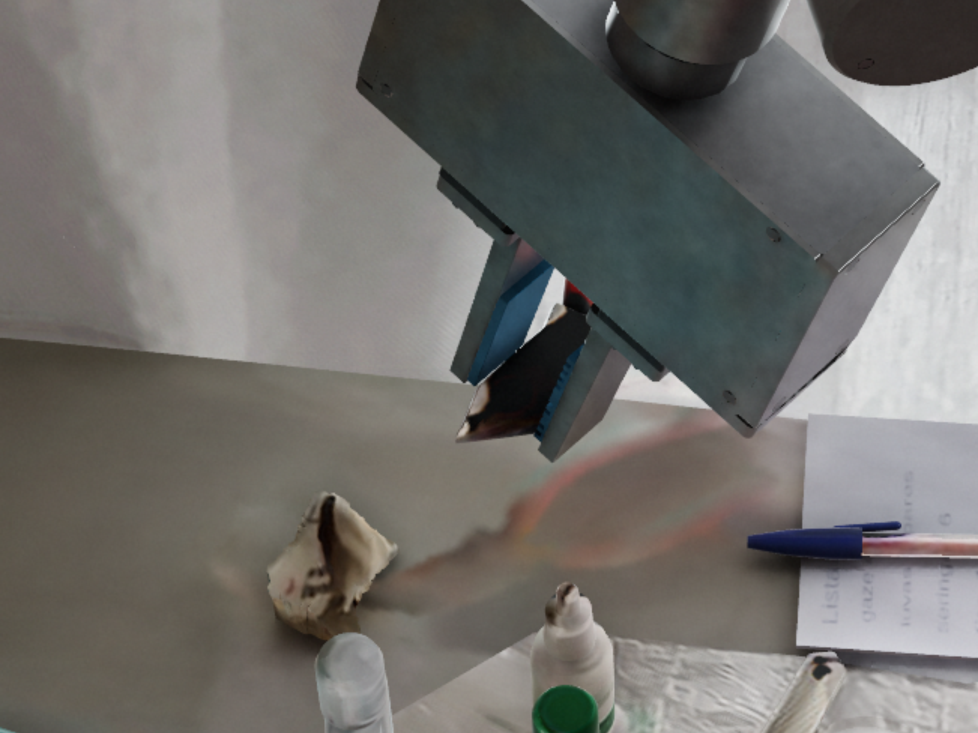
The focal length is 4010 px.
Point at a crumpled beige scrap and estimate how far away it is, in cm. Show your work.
Pixel: (325, 552)
Opposite edges: (298, 630), (357, 512)
Size in the image = sqrt((357 - 298)^2 + (630 - 512)^2) = 132 px
Physical size ≈ 4.2 cm
Depth = focal length * physical size / size in the image = 4010 * 4.2 / 132 = 127.6 cm
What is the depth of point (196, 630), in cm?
125.9
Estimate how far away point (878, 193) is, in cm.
99.1
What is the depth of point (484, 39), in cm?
101.6
